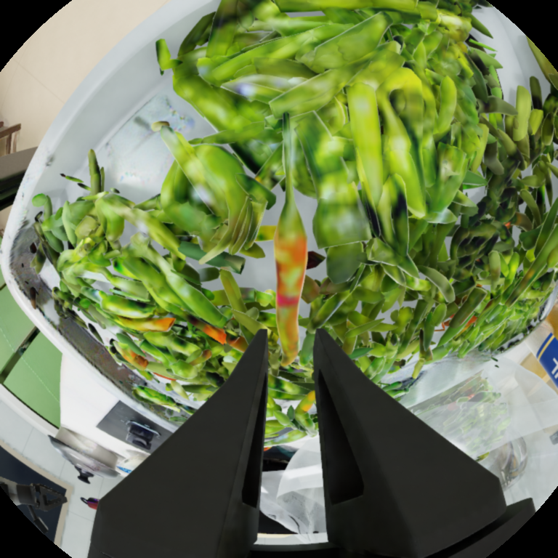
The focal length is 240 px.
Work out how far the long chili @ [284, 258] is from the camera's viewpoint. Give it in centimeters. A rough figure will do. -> 8 centimeters
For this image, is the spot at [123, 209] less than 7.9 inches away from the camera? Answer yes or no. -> yes
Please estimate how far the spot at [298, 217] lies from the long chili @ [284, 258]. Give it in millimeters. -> 14 millimeters
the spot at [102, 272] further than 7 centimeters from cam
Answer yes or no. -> yes
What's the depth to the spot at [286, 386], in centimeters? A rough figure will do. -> 13 centimeters
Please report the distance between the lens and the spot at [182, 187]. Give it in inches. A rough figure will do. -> 3 inches
